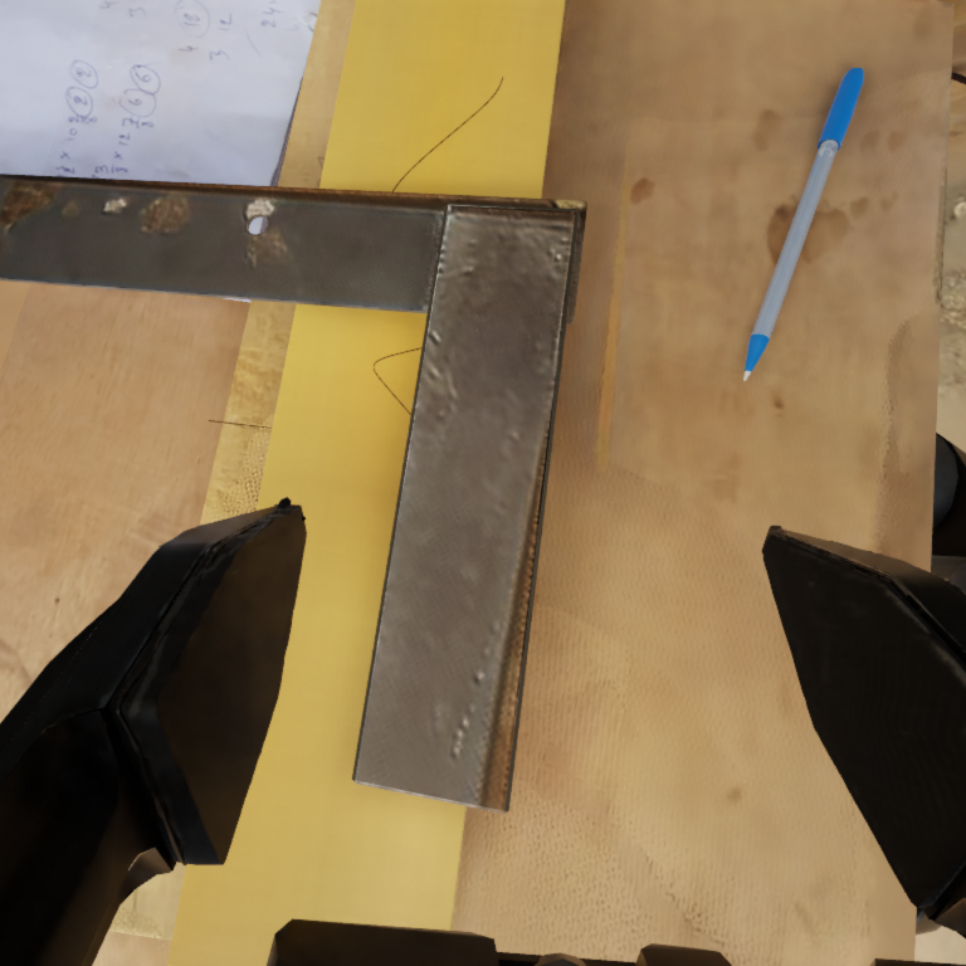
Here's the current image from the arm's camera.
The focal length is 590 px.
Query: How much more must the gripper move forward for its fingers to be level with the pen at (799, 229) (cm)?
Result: 17.7
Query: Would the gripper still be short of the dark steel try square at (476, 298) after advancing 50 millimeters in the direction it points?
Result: yes
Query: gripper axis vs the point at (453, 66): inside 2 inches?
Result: no
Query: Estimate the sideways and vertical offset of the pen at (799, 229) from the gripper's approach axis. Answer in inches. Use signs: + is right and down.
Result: [4.6, -1.1]
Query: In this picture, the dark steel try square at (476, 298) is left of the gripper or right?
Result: left
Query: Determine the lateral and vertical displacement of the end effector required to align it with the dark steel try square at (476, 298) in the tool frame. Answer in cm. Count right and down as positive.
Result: [-1.1, -2.3]
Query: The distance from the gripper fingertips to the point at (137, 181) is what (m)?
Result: 0.174
